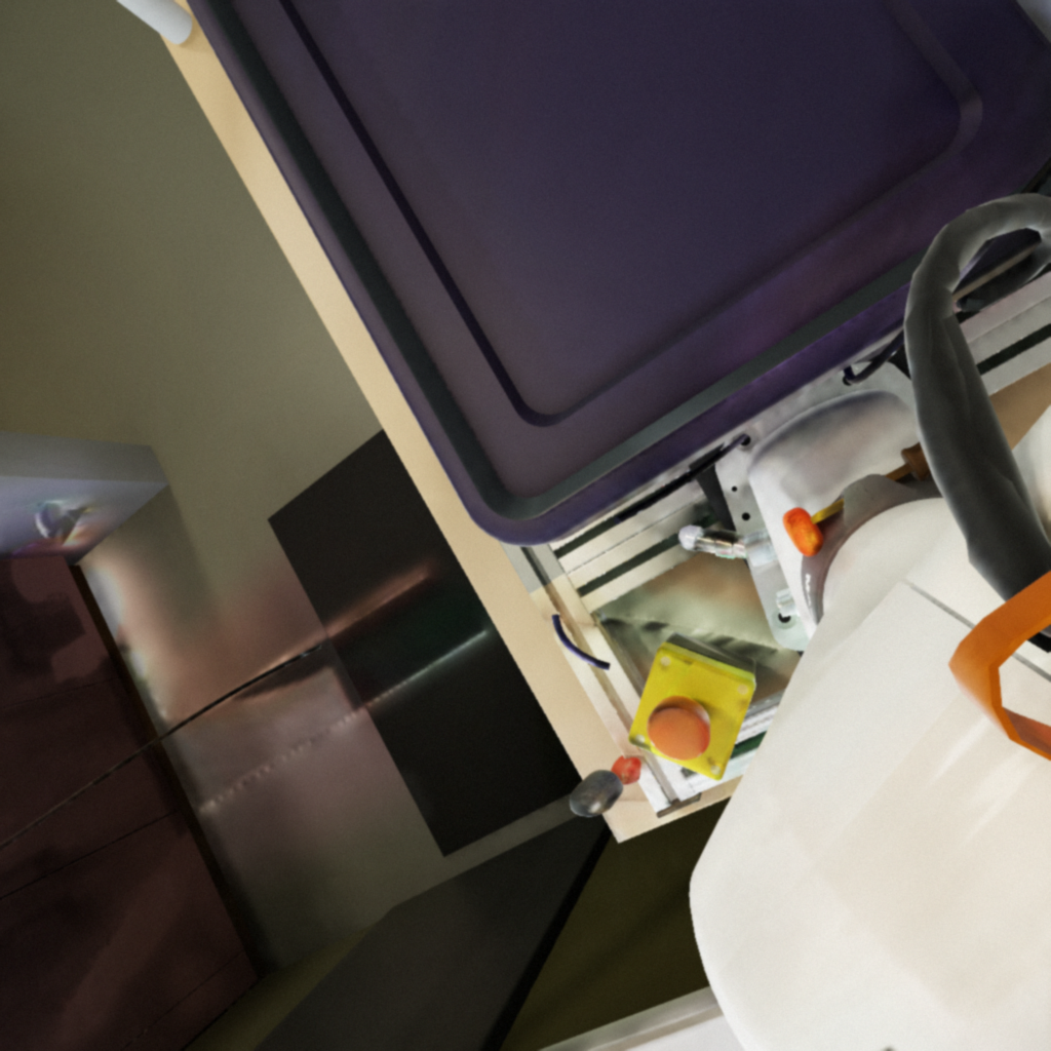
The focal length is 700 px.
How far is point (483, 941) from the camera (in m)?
0.974
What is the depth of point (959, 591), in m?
0.161
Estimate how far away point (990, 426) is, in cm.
15.9
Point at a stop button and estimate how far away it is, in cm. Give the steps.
Pixel: (700, 683)
Edges: (644, 687), (742, 722)
Apparent size = sqrt((742 - 644)^2 + (722 - 687)^2) = 104 px
True size: about 7.1 cm
Distance = focal length * true size / apparent size = 700 * 7.1 / 104 = 47.8 cm
